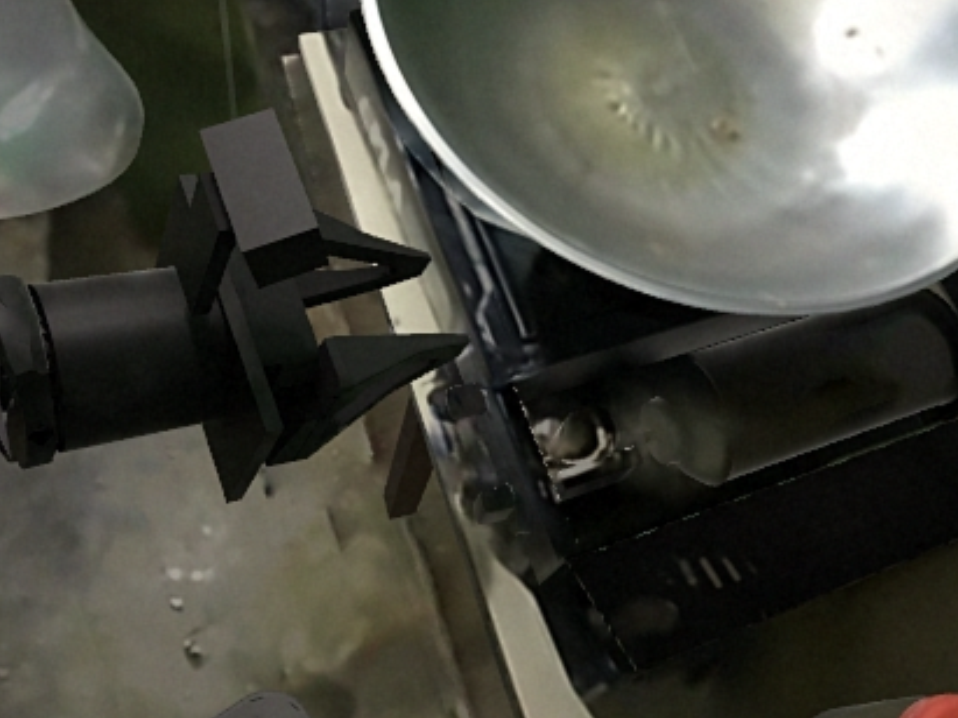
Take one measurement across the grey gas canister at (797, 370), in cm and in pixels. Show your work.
True span ~ 6.4 cm
Edges: (782, 324), (822, 445)
Span in pixels = sqrt((822 - 782)**2 + (445 - 324)**2) = 127 px
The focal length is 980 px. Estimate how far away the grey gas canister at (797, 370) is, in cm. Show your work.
Depth = focal length * true span / span in pixels = 980 * 6.4 / 127 = 49.4 cm
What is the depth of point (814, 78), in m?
0.538
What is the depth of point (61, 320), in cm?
30.7
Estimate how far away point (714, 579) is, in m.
0.421
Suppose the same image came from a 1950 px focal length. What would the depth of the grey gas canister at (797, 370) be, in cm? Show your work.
Depth = focal length * true span / span in pixels = 1950 * 6.4 / 127 = 98.3 cm
